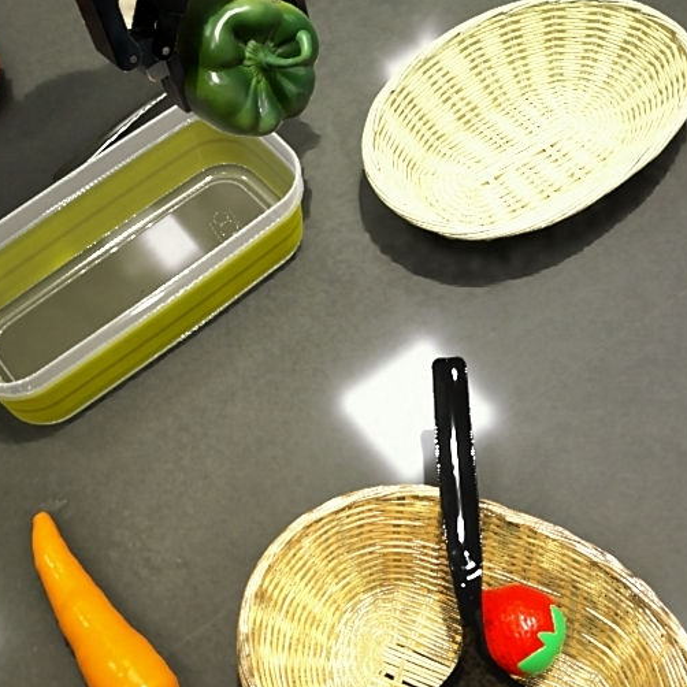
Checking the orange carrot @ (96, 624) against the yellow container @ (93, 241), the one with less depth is the orange carrot.
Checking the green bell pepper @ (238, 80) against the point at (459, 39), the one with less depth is the green bell pepper @ (238, 80).
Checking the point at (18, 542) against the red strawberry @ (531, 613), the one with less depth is the red strawberry @ (531, 613).
